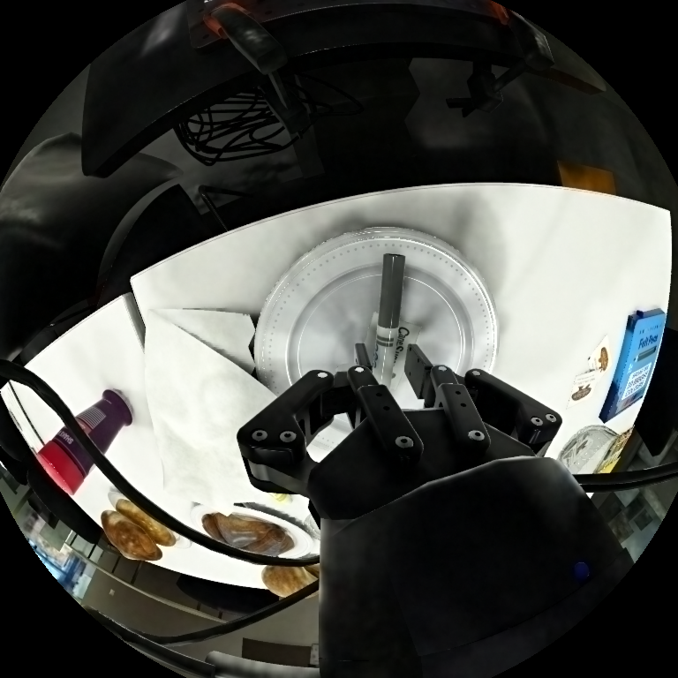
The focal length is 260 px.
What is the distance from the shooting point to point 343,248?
15.1cm

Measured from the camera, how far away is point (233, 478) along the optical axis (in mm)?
207

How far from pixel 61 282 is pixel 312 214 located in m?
0.597

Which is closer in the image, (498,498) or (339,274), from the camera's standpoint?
(498,498)

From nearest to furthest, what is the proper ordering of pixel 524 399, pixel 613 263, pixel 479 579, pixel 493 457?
pixel 479 579 → pixel 493 457 → pixel 524 399 → pixel 613 263

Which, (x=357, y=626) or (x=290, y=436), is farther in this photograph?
(x=290, y=436)

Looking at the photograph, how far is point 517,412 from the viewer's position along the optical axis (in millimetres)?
93

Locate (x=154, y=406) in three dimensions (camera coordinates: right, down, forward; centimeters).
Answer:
(-17.0, 6.2, 18.8)

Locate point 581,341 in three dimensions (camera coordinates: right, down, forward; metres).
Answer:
(0.264, 0.002, 0.190)

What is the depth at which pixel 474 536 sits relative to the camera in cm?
2.7

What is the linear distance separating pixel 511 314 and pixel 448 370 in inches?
4.29

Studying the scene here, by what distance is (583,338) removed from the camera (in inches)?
7.45

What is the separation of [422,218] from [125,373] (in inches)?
11.73

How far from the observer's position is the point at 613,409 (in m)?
0.214

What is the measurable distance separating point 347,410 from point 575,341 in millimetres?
257

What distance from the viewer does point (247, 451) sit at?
75 mm

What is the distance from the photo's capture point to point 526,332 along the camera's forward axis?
0.185 meters
